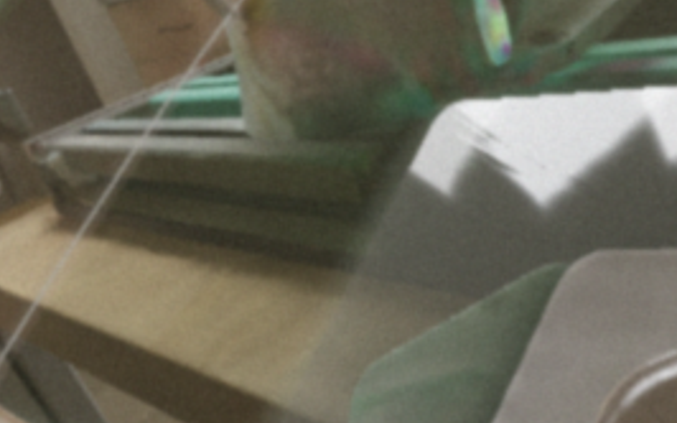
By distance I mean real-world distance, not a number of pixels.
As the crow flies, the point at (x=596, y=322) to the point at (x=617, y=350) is 0.8 cm.
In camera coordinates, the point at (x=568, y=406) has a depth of 14.2 cm.
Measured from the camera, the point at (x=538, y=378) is 14.9 cm away.
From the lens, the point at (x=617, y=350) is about 14.2 cm away.
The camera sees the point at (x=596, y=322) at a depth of 14.8 cm.
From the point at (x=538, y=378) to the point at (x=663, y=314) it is 2.9 cm.
